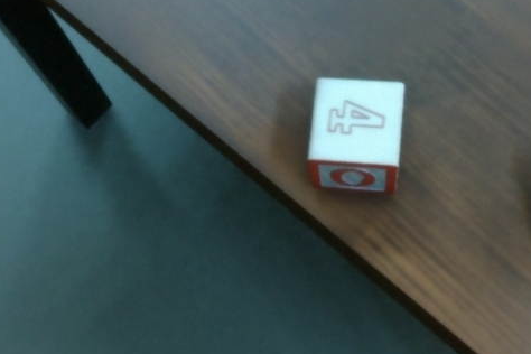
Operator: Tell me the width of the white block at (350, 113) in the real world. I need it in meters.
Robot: about 0.030 metres
